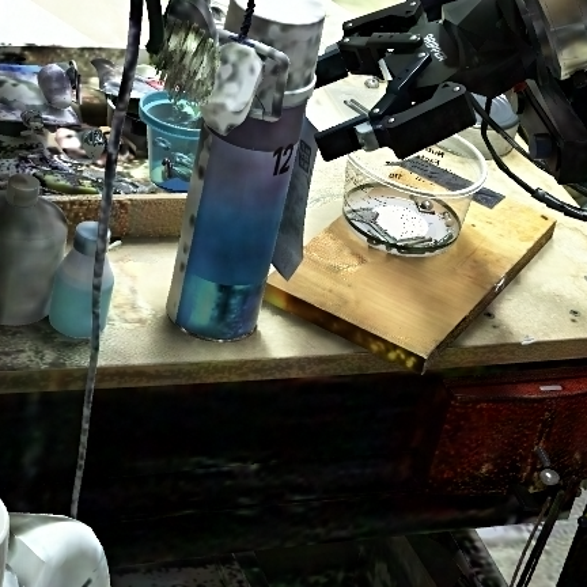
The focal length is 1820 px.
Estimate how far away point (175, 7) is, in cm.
106.9
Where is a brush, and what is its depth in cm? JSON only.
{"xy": [190, 41], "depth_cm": 106.9}
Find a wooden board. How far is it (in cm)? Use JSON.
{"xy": [341, 279], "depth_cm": 137.5}
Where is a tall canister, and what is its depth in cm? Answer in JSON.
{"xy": [239, 205], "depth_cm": 124.5}
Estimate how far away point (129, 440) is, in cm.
133.0
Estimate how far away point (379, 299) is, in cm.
136.3
